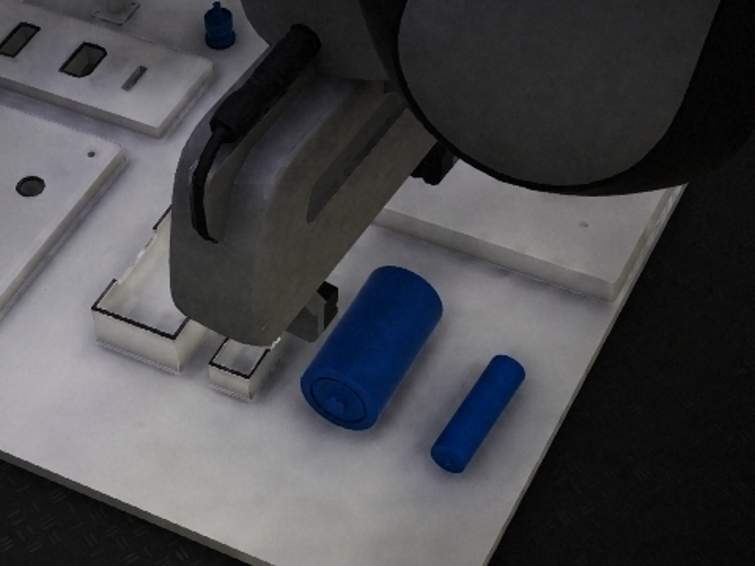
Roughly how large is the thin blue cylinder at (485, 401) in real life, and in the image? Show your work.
Actual span: about 5.1 cm
Opposite edges: (442, 467), (514, 359)
Span in the image = sqrt((514 - 442)^2 + (467 - 359)^2) = 130 px
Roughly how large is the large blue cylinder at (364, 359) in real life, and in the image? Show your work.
Actual span: about 6.6 cm
Opposite edges: (325, 419), (420, 276)
Span in the image = sqrt((420 - 325)^2 + (419 - 276)^2) = 172 px
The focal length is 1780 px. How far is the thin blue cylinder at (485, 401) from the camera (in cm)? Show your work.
Distance = focal length * actual span / span in the image = 1780 * 5.1 / 130 = 69.8 cm
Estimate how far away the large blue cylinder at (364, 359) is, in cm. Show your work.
Distance = focal length * actual span / span in the image = 1780 * 6.6 / 172 = 68.3 cm
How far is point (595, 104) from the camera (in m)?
0.384
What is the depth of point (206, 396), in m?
0.690
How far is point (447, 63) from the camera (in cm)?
39.4
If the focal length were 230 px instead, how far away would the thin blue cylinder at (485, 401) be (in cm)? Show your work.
Distance = focal length * actual span / span in the image = 230 * 5.1 / 130 = 9.0 cm
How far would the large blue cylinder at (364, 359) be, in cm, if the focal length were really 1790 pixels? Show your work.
Distance = focal length * actual span / span in the image = 1790 * 6.6 / 172 = 68.7 cm
